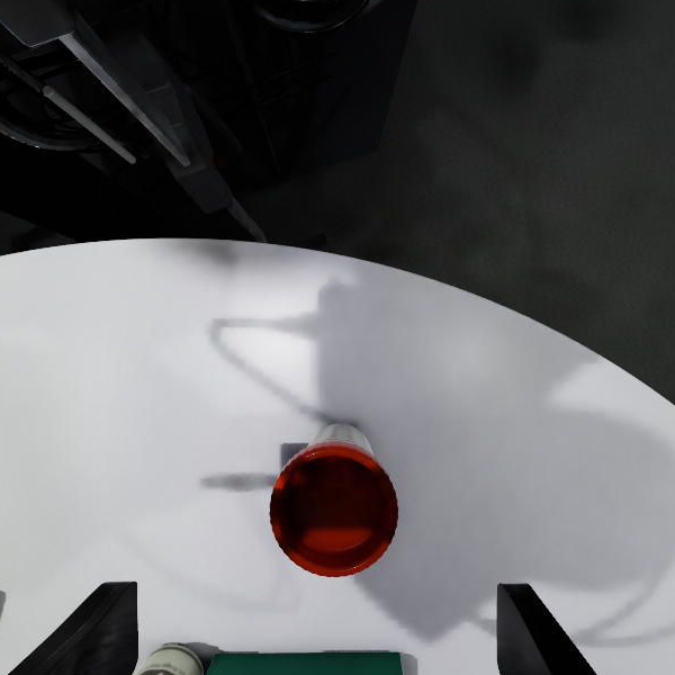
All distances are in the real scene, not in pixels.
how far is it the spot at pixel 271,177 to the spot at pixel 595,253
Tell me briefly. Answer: Straight line: 42.5 inches.
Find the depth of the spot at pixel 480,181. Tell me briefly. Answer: Its depth is about 33.9 inches.
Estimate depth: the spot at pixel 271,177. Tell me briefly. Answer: Close to 35.8 inches.
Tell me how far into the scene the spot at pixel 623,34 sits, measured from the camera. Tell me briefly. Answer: Looks like 32.8 inches.
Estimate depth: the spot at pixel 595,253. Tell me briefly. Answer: It's roughly 32.7 inches from the lens.
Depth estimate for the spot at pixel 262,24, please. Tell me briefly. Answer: I'd estimate 18.4 inches.
